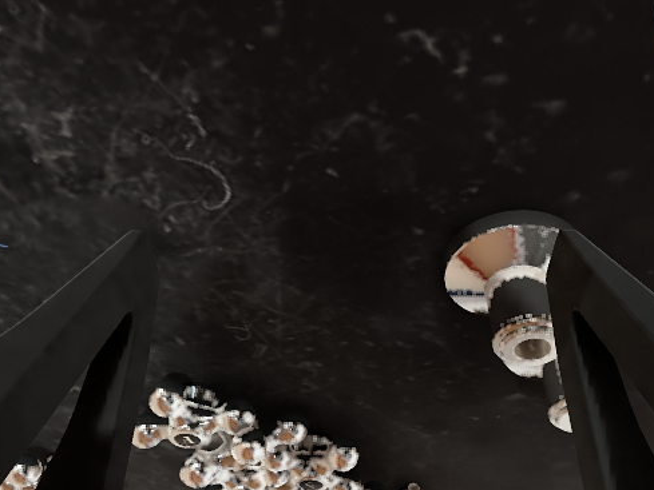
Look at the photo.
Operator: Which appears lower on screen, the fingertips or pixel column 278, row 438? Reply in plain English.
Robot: In the photo, pixel column 278, row 438 appears lower than the fingertips.
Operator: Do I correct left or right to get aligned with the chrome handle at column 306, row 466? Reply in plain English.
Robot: Left for the chrome handle at column 306, row 466.
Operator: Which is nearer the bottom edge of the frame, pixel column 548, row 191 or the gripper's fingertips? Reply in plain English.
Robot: The gripper's fingertips are nearer the bottom of the frame than pixel column 548, row 191.
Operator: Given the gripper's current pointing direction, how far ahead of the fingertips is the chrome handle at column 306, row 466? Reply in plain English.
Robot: The chrome handle at column 306, row 466: 7.4 cm.
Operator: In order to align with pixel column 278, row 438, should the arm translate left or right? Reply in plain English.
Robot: left
